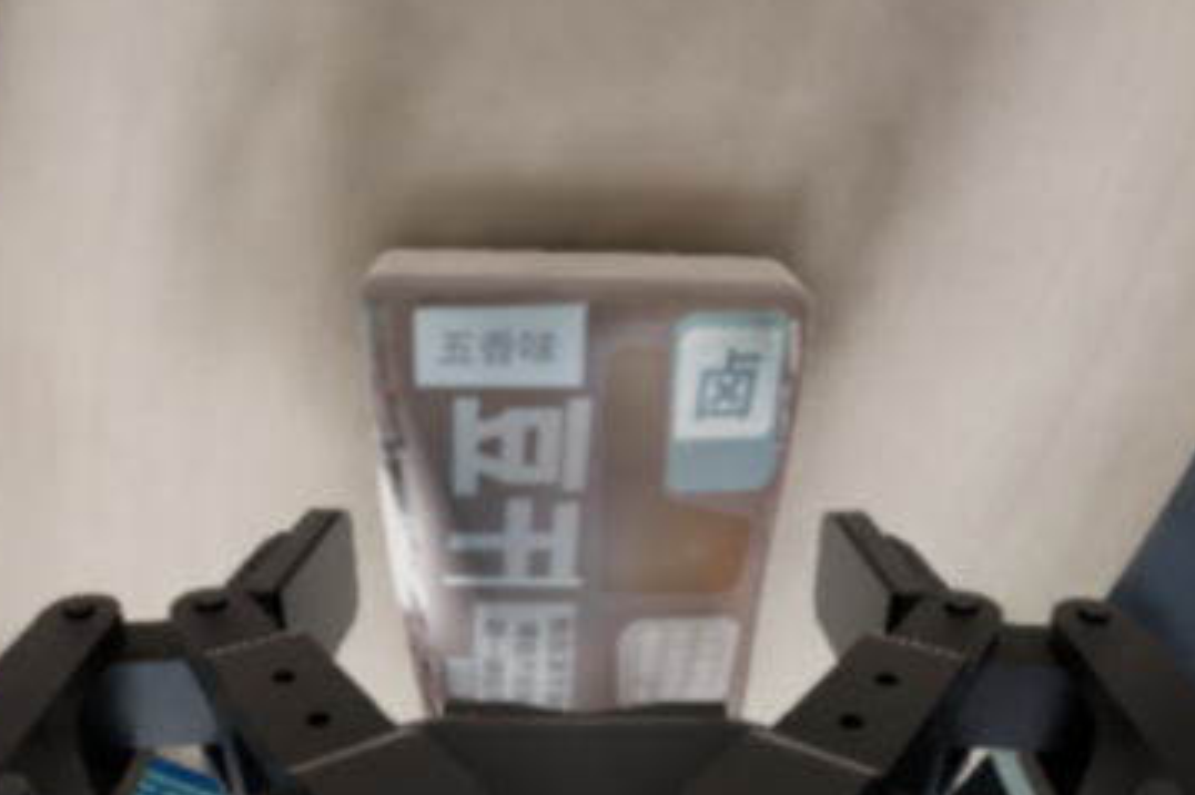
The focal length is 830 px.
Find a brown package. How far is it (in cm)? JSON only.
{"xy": [577, 380], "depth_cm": 15.0}
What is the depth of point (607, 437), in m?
0.15
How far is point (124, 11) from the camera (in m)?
0.14
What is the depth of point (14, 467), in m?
0.19
